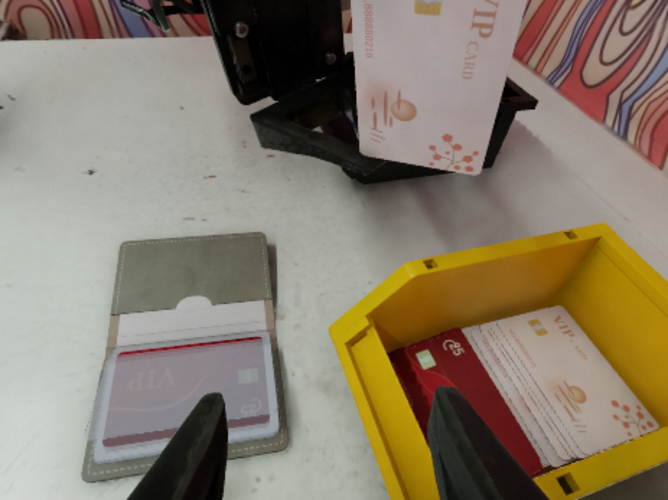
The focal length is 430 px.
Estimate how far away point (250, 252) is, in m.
0.315
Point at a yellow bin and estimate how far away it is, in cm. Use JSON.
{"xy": [459, 293], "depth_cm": 25.3}
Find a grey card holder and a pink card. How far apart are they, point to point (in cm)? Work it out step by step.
Grey card holder: at (211, 306), depth ≈ 28.6 cm
Pink card: at (426, 64), depth ≈ 15.1 cm
Difference in the image plane ≈ 15.6 cm
Depth difference = 28.6 - 15.1 = 13.5 cm
Straight-line distance = √(difference in the image plane² + depth difference²) = √(15.6² + 13.5²) = 20.6 cm
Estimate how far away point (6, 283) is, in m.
0.293
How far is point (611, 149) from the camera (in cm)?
48.7
